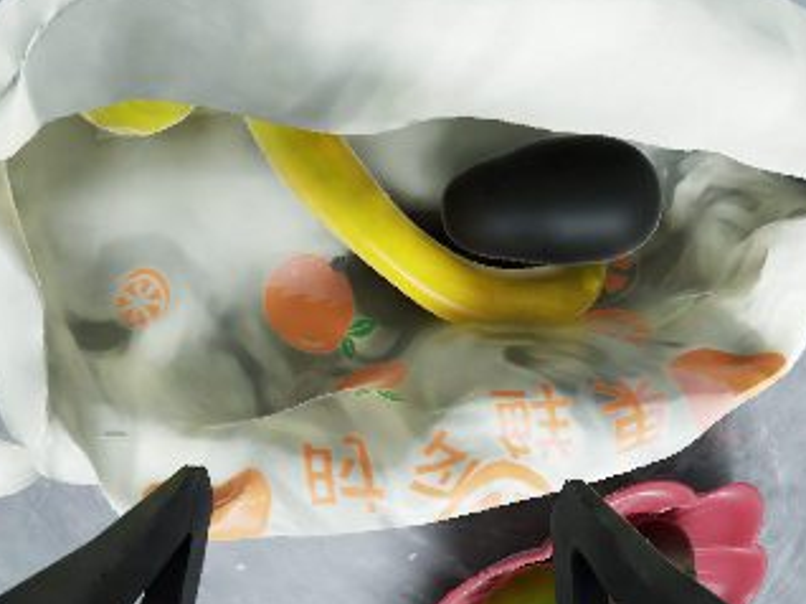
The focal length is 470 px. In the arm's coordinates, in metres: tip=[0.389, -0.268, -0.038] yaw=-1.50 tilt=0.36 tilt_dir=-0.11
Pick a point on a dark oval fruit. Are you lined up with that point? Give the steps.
Dark oval fruit: pixel (538, 209)
Where the gripper would land: (369, 406)
Offset right in the picture ≈ 0.057 m
Offset up in the picture ≈ 0.068 m
Picture right, in the arm's axes = (cos(yaw), sin(yaw)) = (cos(-1.50), sin(-1.50)) = (0.071, -0.997)
Picture up, in the arm's axes = (-sin(yaw), cos(yaw)) = (0.997, 0.071)
Move = offset right × picture right + offset up × picture up = 0.057 × (0.071, -0.997) + 0.068 × (0.997, 0.071) = (0.072, -0.052) m
Target = tip + move = (0.389, -0.268) + (0.072, -0.052) = (0.461, -0.320) m
Distance to move = √(0.072² + (-0.052)²) = 0.089 m
Lined up (within 0.02 m)? 0.089 ≥ 0.02, so no
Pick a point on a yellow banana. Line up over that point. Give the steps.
Yellow banana: pixel (356, 201)
Where the gripper would land: (369, 406)
Offset right in the picture ≈ -0.006 m
Offset up in the picture ≈ 0.068 m
Picture right, in the arm's axes = (cos(yaw), sin(yaw)) = (cos(-1.50), sin(-1.50)) = (0.071, -0.997)
Picture up, in the arm's axes = (-sin(yaw), cos(yaw)) = (0.997, 0.071)
Move = offset right × picture right + offset up × picture up = -0.006 × (0.071, -0.997) + 0.068 × (0.997, 0.071) = (0.067, 0.011) m
Target = tip + move = (0.389, -0.268) + (0.067, 0.011) = (0.456, -0.257) m
Distance to move = √(0.067² + 0.011²) = 0.068 m
Lined up to begin with (within 0.02 m)? 0.068 ≥ 0.02, so no
